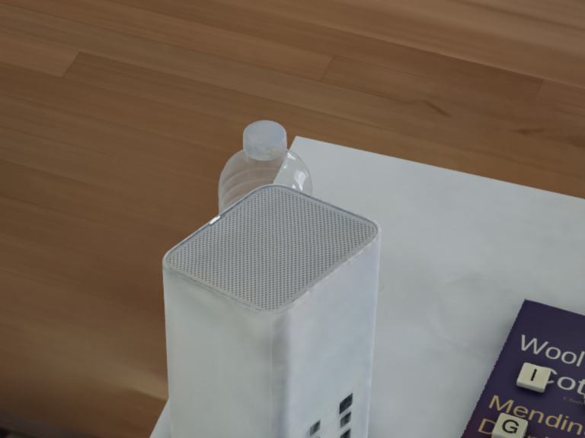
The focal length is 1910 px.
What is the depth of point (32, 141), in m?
2.427
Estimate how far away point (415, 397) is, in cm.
132.2
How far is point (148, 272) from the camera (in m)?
2.263
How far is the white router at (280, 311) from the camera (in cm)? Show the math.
Real size ~ 12.9 cm
Endpoints: (164, 311), (376, 311)
Apparent size = 376 - 164 = 212 px
Distance = focal length * real size / apparent size = 1910 * 12.9 / 212 = 116.2 cm
